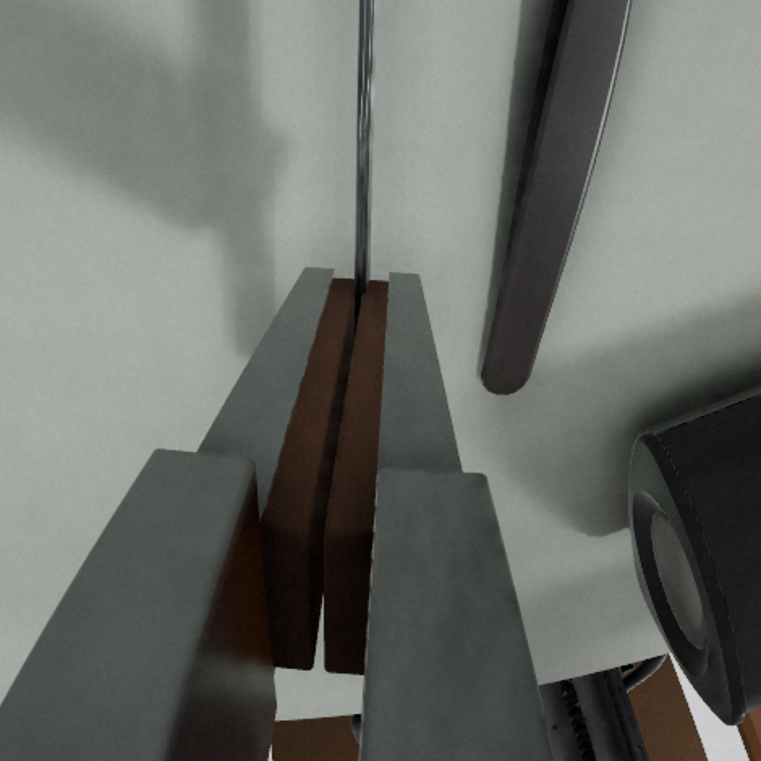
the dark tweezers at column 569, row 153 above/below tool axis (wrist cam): 2.1 cm up
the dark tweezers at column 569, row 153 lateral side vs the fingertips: Right
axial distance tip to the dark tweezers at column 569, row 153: 1.7 cm
